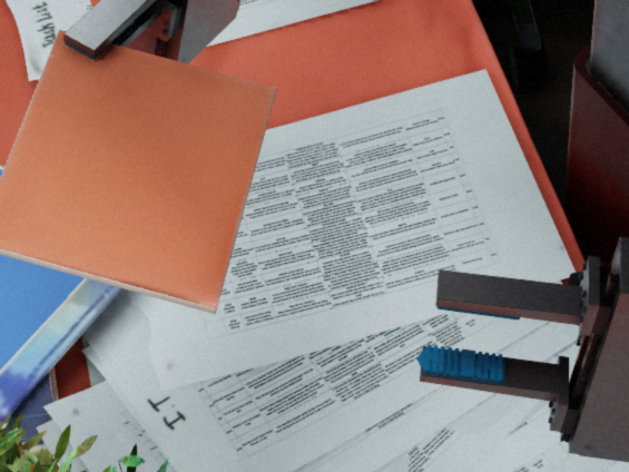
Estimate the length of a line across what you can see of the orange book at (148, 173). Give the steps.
Real span ≈ 13.8 cm
Edges: (16, 137), (245, 200)
Span in the image = √((245 − 16)² + (200 − 137)²) = 238 px
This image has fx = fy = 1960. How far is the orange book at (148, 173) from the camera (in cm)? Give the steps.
Distance = focal length × real span / span in the image = 1960 × 13.8 / 238 = 113.6 cm
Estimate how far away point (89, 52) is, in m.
1.192
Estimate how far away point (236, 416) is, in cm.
144.4
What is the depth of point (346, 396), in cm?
145.3
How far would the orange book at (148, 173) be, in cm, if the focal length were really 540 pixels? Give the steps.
Distance = focal length × real span / span in the image = 540 × 13.8 / 238 = 31.3 cm
